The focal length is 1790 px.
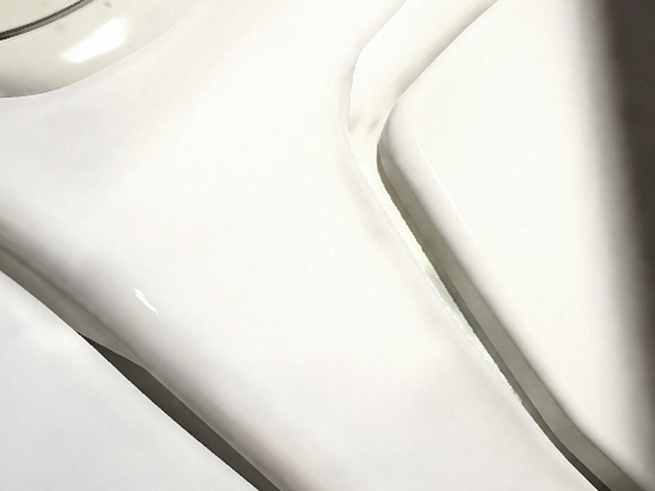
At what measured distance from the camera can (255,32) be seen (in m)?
0.493

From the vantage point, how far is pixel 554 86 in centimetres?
51.2

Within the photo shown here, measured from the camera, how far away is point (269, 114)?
47.9cm

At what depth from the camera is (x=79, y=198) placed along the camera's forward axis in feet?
1.499

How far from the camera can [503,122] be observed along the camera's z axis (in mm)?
502

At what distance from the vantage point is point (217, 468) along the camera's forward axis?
1.449ft

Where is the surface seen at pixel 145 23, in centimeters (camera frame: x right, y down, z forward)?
(-5.0, -6.1, 49.3)

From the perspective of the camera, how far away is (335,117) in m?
0.487

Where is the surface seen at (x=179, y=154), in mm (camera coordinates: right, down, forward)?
(-38, -24, 467)

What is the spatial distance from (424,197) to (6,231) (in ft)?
0.369

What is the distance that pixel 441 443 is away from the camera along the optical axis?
45.3 cm

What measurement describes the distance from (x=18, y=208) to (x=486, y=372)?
12.7 cm

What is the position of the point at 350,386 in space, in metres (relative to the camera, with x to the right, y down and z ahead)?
(0.006, 0.036, 0.452)

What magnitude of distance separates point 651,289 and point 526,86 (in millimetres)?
69

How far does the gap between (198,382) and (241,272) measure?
3.2cm

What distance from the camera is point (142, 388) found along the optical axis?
1.518 ft

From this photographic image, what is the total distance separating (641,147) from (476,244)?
65 mm
